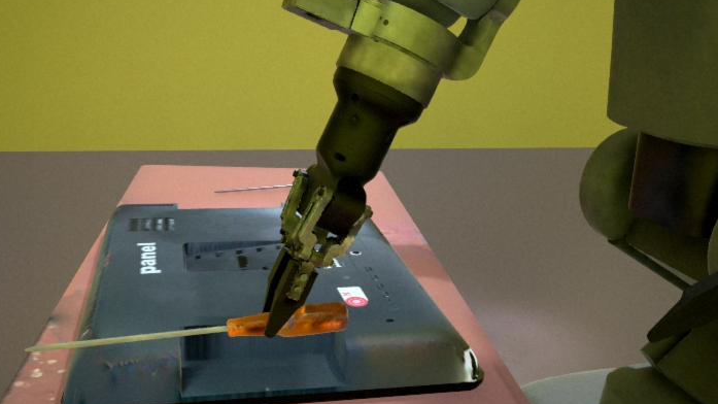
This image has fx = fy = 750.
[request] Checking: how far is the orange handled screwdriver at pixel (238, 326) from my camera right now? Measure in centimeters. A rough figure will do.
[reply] 55 cm.
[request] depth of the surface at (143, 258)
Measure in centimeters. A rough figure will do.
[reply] I'd estimate 79 cm.
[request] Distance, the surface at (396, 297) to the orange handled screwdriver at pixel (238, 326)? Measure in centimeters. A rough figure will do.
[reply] Estimated: 22 cm.
